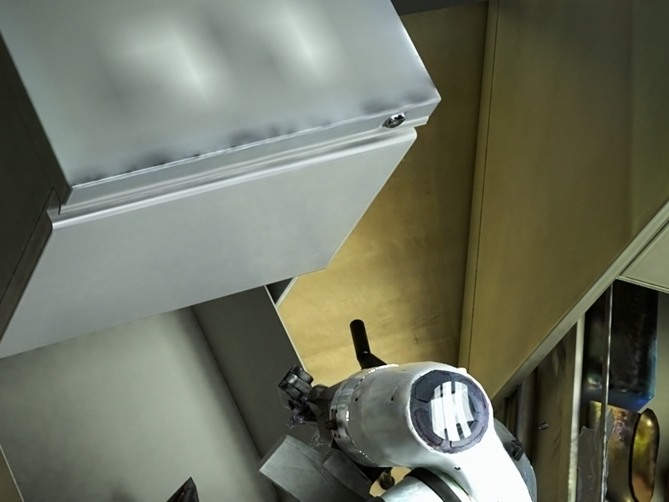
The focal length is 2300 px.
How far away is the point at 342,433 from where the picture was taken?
1991mm

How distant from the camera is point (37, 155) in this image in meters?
1.977

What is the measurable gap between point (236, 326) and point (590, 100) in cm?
47.2

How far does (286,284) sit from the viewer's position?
96.42 inches

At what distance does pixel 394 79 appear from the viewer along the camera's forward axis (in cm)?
210.4

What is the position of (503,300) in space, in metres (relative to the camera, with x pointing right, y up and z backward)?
(0.198, -0.058, -2.697)

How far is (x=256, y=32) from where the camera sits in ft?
6.817

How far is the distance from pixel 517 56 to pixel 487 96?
0.101 metres

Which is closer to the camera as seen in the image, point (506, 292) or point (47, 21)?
point (47, 21)

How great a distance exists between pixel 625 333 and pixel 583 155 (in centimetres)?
20.9

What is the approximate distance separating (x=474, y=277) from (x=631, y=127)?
0.464m

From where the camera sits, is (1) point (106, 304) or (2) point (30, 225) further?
(1) point (106, 304)

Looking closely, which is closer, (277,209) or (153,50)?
(153,50)

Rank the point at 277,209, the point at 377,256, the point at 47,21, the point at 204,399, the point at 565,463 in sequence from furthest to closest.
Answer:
the point at 377,256
the point at 204,399
the point at 565,463
the point at 277,209
the point at 47,21

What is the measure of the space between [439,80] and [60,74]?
109.4cm

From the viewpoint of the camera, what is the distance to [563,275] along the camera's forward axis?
250.9 cm

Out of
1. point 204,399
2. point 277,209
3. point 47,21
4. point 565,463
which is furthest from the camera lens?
point 204,399

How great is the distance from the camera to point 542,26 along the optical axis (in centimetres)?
283.2

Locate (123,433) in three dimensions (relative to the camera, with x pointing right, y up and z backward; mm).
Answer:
(-233, -202, -2543)

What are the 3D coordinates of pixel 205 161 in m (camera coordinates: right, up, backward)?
(-0.112, 0.078, -2.004)

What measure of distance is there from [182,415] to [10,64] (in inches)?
27.46

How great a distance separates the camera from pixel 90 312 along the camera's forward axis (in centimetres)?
220.6

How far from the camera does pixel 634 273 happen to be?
7.805ft
